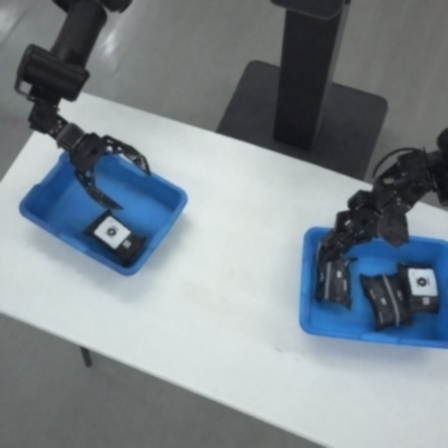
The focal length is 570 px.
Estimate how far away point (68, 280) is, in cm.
128.6
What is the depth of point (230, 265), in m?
1.30
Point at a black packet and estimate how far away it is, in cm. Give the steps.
Position in the image: (337, 290)
Edges: (316, 279), (350, 283)
Apparent size = √((350 − 316)² + (283 − 279)²) = 34 px
Physical size ≈ 7.4 cm
Depth = focal length × physical size / apparent size = 570 × 7.4 / 34 = 124.1 cm
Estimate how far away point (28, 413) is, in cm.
188.9
